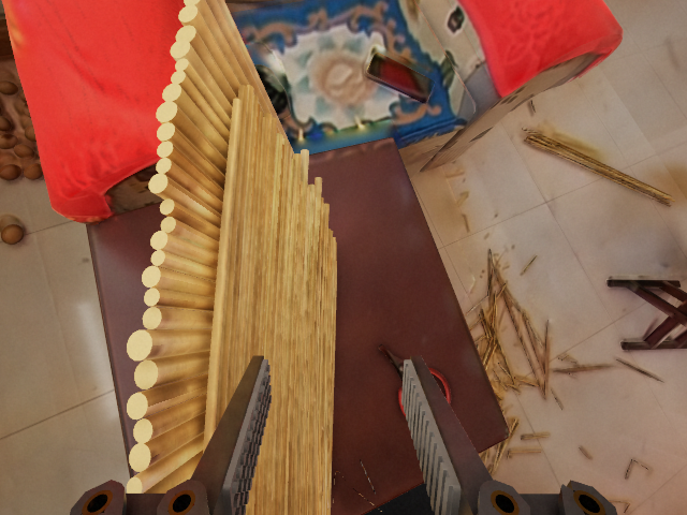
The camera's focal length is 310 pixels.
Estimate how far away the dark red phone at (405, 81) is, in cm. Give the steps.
Actual span ≈ 16.4 cm
Edges: (369, 63), (430, 94)
Span in pixels = sqrt((430 - 369)^2 + (94 - 63)^2) = 68 px
Depth = focal length * actual span / span in pixels = 310 * 16.4 / 68 = 74.8 cm
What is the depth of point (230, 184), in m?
0.212
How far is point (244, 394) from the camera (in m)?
0.114
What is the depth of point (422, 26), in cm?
82.3
